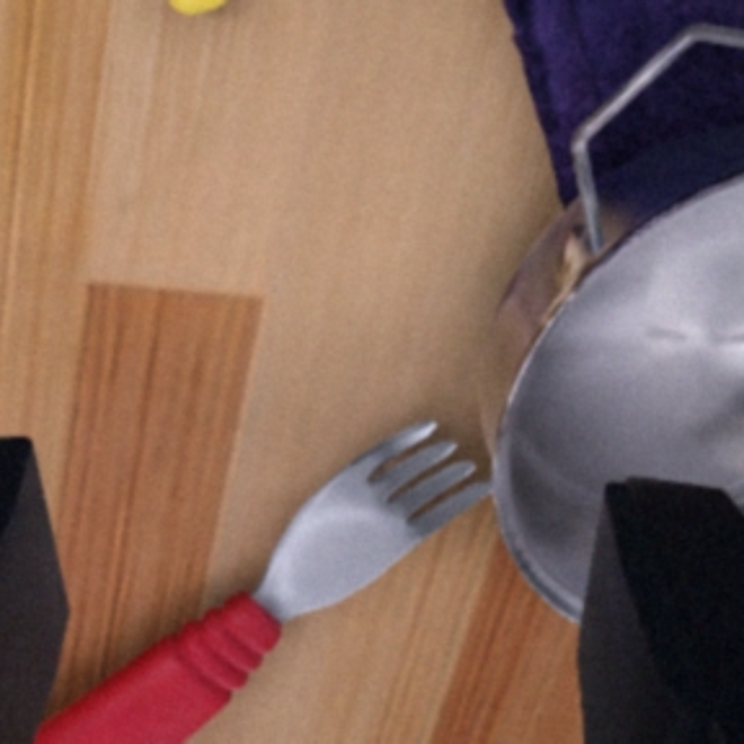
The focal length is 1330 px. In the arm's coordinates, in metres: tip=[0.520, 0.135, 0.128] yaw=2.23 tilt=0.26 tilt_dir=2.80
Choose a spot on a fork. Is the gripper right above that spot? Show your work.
Fork: at (233, 644)
Where the gripper would land: (187, 112)
Gap right in the picture ≈ 0.001 m
Gap up in the picture ≈ -0.106 m
Picture right, in the arm's axes = (cos(yaw), sin(yaw)) = (cos(2.23), sin(2.23)) = (-0.612, 0.790)
Picture up, in the arm's axes = (-sin(yaw), cos(yaw)) = (-0.790, -0.612)
Move = gap right · picture right + gap up · picture up = 0.001 · (-0.612, 0.790) + (-0.106) · (-0.790, -0.612) = (0.083, 0.066) m
Goal = tip + move = (0.520, 0.135) + (0.083, 0.066) = (0.603, 0.201) m
Distance to move = √(0.083² + 0.066²) = 0.106 m
Lined up (within 0.02 m)? 0.106 ≥ 0.02, so no
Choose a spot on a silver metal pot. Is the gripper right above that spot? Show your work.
Silver metal pot: at (636, 311)
Where the gripper would land: (187, 112)
Gap right in the picture ≈ 0.081 m
Gap up in the picture ≈ -0.042 m
Picture right, in the arm's axes = (cos(yaw), sin(yaw)) = (cos(2.23), sin(2.23)) = (-0.612, 0.790)
Picture up, in the arm's axes = (-sin(yaw), cos(yaw)) = (-0.790, -0.612)
Move = gap right · picture right + gap up · picture up = 0.081 · (-0.612, 0.790) + (-0.042) · (-0.790, -0.612) = (-0.016, 0.090) m
Goal = tip + move = (0.520, 0.135) + (-0.016, 0.090) = (0.504, 0.225) m
Distance to move = √((-0.016)² + 0.090²) = 0.091 m
Lined up (within 0.02 m)? 0.091 ≥ 0.02, so no
